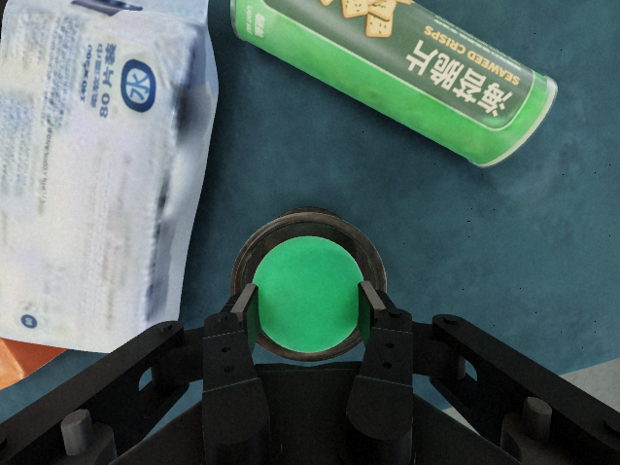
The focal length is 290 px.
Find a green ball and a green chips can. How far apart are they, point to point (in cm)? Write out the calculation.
Green ball: at (315, 305), depth ≈ 13.0 cm
Green chips can: at (414, 61), depth ≈ 16.6 cm
Gap across the image ≈ 14.5 cm
Depth gap = 16.6 - 13.0 = 3.6 cm
Total distance = sqrt(gap across the image^2 + depth gap^2) = sqrt(14.5^2 + 3.6^2) = 14.9 cm
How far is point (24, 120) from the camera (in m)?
0.15
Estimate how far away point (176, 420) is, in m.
0.06
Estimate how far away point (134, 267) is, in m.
0.17
